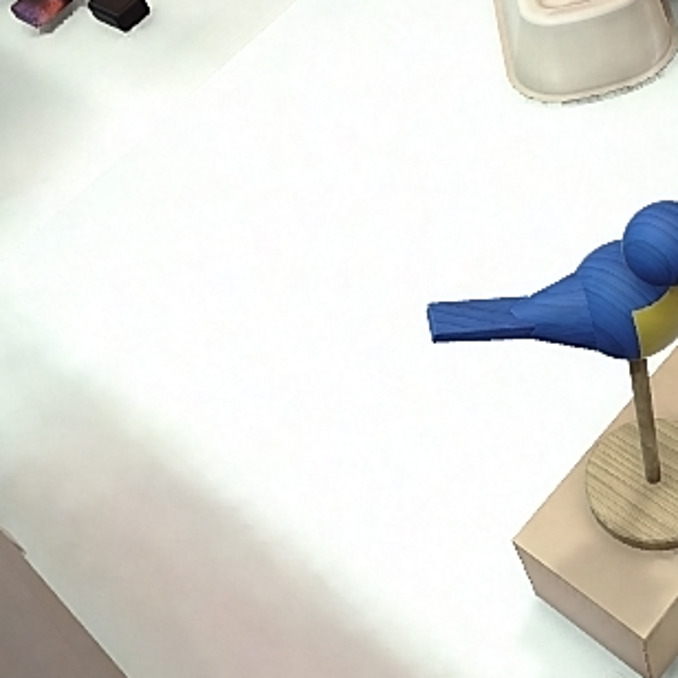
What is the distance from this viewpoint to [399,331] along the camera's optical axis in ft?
1.79

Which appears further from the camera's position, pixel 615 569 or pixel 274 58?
pixel 274 58

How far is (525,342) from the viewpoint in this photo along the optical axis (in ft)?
1.68

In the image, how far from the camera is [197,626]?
0.48 meters

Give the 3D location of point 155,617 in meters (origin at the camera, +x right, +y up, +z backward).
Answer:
(-0.093, -0.142, -0.492)

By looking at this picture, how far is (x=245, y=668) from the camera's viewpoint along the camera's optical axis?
1.508ft

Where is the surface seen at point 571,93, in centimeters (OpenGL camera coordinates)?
(14.9, 15.7, -60.4)

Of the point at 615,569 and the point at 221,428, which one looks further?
the point at 221,428

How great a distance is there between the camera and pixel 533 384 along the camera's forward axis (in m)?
0.50

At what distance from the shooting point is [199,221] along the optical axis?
65.5cm

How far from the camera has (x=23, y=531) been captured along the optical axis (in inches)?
21.74

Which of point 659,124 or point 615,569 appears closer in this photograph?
point 615,569

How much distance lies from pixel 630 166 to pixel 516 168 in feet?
0.23

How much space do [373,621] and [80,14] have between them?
2.082 ft

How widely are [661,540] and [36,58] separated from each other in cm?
69.6

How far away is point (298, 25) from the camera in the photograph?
748mm

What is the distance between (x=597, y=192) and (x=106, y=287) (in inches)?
12.73
